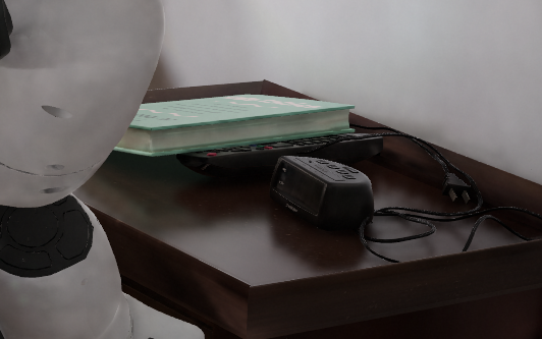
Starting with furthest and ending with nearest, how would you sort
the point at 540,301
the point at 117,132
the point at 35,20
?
the point at 540,301, the point at 117,132, the point at 35,20

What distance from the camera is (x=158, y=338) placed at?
4.554 feet

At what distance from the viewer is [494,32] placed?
73.67 inches

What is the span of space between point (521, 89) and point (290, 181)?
256 millimetres

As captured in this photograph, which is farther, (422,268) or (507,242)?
(507,242)

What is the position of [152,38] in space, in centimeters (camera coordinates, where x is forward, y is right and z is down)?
(106.2, -6.1, -6.8)

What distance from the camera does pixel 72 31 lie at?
1.037 m

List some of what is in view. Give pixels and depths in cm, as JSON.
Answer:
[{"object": "black power cord", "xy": [456, 190], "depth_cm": 181.4}, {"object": "black alarm clock", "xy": [336, 188], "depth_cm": 167.9}, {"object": "mint green book", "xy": [186, 132], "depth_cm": 178.6}]

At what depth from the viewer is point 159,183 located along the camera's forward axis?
177.3 cm

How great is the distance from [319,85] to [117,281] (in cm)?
77.5

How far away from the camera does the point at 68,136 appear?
108.2 cm

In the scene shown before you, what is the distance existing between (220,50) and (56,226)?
3.070 feet

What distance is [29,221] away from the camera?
1273 mm

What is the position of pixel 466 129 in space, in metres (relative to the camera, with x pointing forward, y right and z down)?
(1.911, 0.182, -0.037)

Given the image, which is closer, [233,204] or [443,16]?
[233,204]

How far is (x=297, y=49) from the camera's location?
209.0 centimetres

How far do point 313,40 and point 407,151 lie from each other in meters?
0.226

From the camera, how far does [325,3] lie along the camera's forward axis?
2051 millimetres
